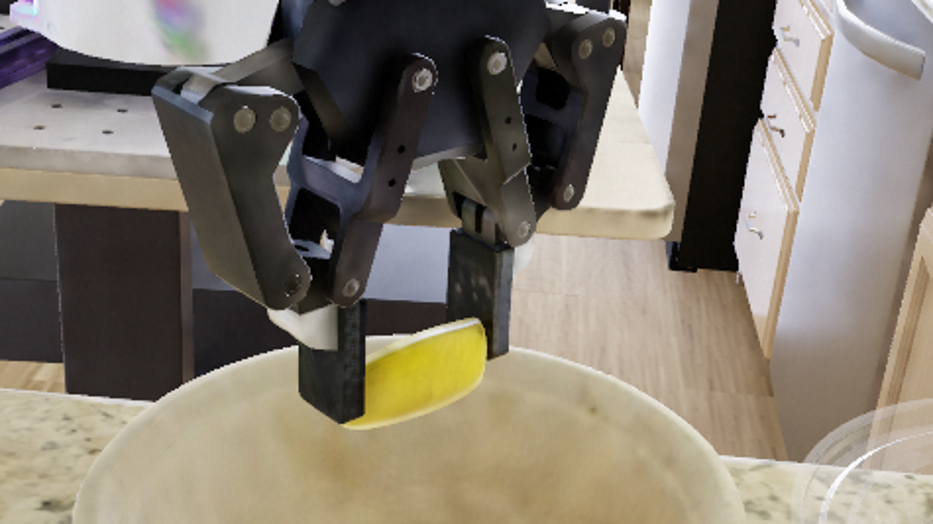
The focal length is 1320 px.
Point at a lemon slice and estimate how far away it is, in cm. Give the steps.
Pixel: (452, 362)
Opposite edges: (399, 339), (424, 413)
Apparent span = √((424 − 399)² + (413 − 339)²) = 78 px
Real span ≈ 2.4 cm
Depth = focal length × real span / apparent span = 1320 × 2.4 / 78 = 40.6 cm
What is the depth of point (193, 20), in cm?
78.1
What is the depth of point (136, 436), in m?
0.432
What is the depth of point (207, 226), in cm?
32.5
